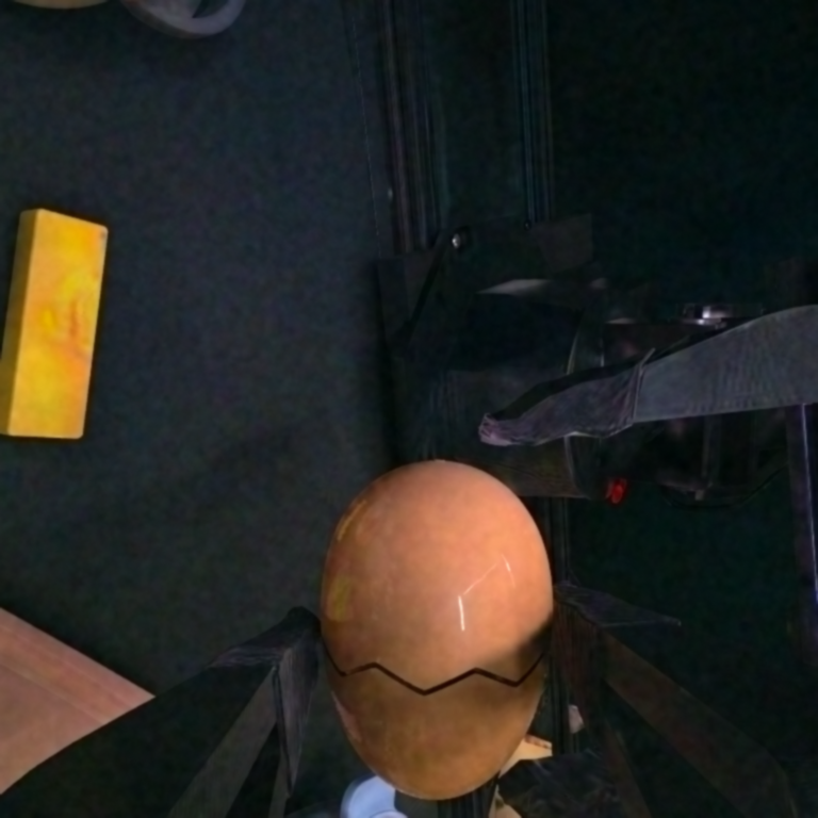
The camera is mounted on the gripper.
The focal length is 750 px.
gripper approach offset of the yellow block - 0.13 meters
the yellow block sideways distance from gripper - left 0.12 meters
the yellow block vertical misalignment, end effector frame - up 0.02 meters
